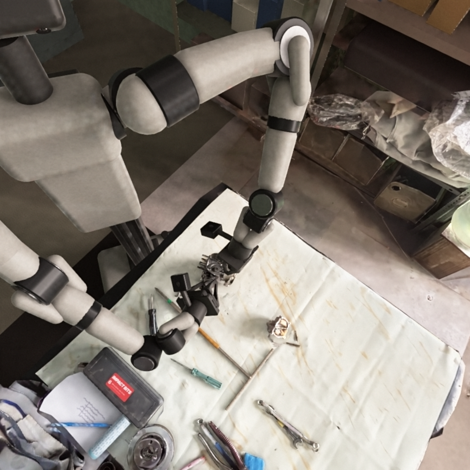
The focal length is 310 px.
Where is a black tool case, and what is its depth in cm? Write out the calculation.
Position in the image: (120, 372)
Opposite edges: (94, 358), (153, 415)
Span in pixels = √((153 - 94)² + (415 - 358)²) = 82 px
Physical span ≈ 20.4 cm
Distance from the camera = focal length × physical span / span in pixels = 310 × 20.4 / 82 = 77.1 cm
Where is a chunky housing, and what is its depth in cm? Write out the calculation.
Position in the image: (282, 323)
Opposite edges: (275, 336), (282, 316)
Span in pixels = √((282 - 275)² + (336 - 316)²) = 21 px
Physical span ≈ 5.5 cm
Distance from the camera = focal length × physical span / span in pixels = 310 × 5.5 / 21 = 81.2 cm
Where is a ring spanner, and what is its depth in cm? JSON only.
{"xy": [212, 440], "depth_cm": 76.5}
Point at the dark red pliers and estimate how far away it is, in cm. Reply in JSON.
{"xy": [223, 439], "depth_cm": 76.0}
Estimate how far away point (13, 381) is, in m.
1.50
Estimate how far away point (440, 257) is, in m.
1.74
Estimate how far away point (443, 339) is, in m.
1.72
